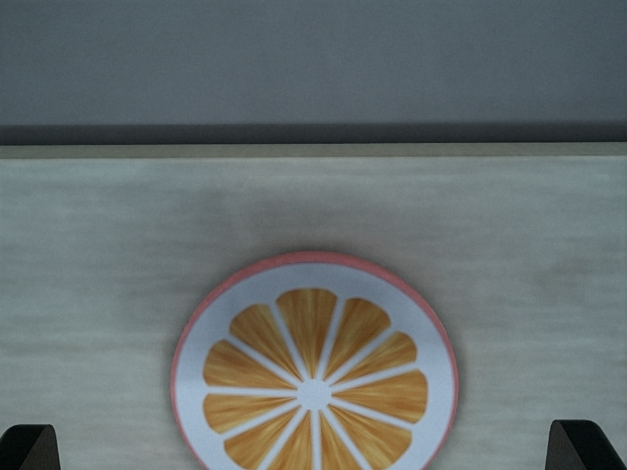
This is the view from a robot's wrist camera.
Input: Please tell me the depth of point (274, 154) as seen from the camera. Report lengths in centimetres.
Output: 14.0
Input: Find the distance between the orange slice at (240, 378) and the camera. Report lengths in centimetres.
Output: 14.5
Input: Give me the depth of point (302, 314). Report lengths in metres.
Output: 0.140
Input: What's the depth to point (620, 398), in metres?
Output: 0.150
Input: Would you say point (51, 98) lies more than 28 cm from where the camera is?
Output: no
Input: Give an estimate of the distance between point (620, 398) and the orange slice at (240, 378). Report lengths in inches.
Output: 3.1
